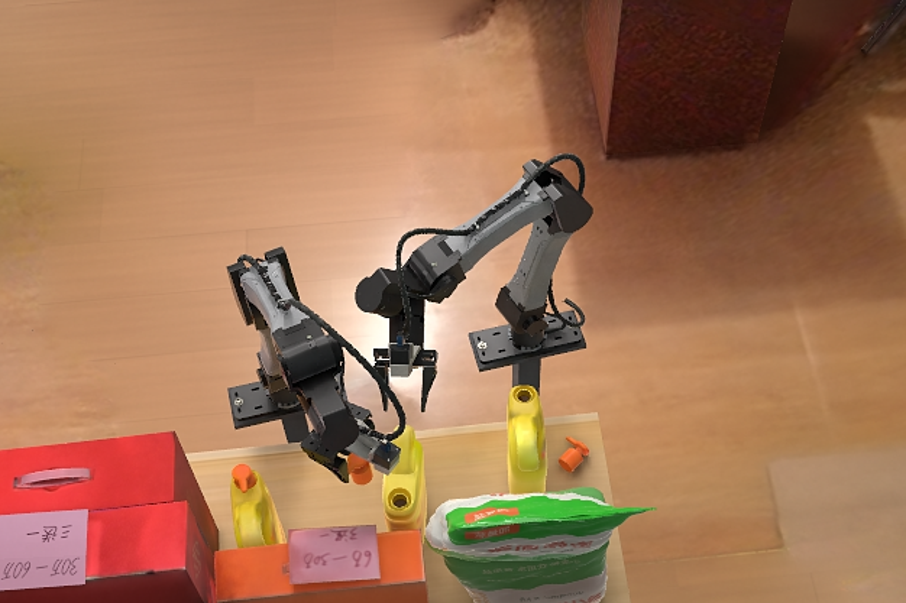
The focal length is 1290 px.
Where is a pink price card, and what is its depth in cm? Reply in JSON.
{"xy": [58, 545], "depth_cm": 180.6}
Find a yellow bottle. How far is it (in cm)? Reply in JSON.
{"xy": [527, 467], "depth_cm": 209.1}
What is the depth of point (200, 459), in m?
2.30
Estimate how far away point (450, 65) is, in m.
3.82
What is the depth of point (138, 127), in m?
3.67
